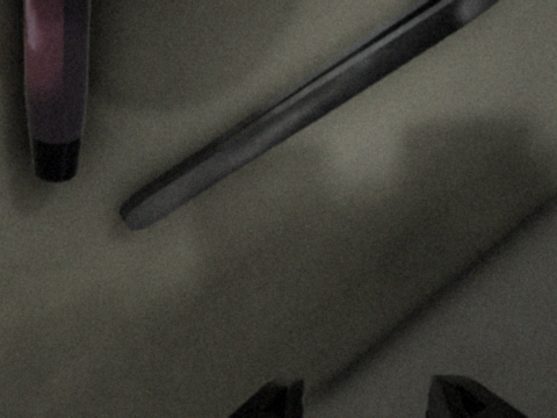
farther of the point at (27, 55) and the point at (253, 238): The point at (253, 238)
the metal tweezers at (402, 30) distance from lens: 7.0 inches
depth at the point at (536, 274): 9.4 inches
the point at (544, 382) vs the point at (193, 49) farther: The point at (544, 382)
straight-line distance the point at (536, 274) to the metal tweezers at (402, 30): 3.7 inches
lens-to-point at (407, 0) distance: 7.1 inches
